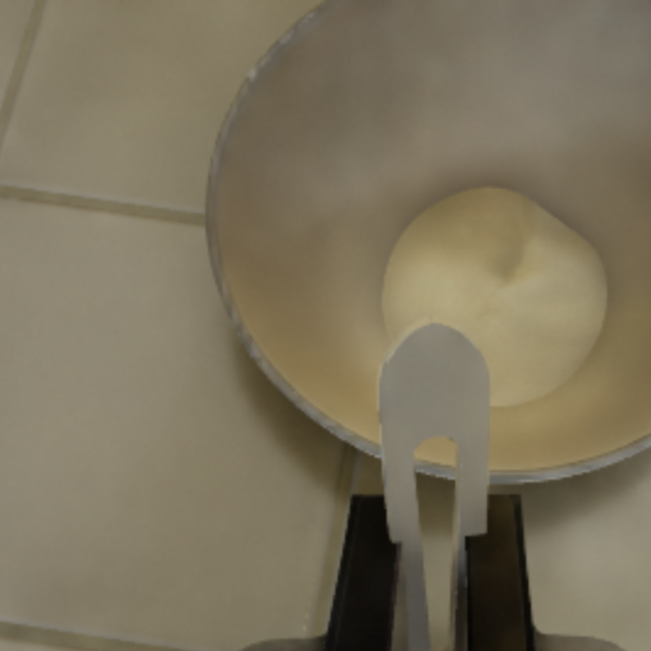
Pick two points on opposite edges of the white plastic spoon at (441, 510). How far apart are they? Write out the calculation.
True span: about 1.2 cm
Opposite edges: (387, 510), (486, 510)
Apparent span = 486 - 387 = 99 px
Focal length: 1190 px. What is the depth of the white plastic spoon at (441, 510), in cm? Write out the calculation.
Distance = focal length * true span / apparent span = 1190 * 1.2 / 99 = 14.4 cm
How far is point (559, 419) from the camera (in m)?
0.282
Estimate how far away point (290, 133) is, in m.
0.281
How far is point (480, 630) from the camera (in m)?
0.129
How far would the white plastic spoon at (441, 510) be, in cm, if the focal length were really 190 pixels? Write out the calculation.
Distance = focal length * true span / apparent span = 190 * 1.2 / 99 = 2.3 cm
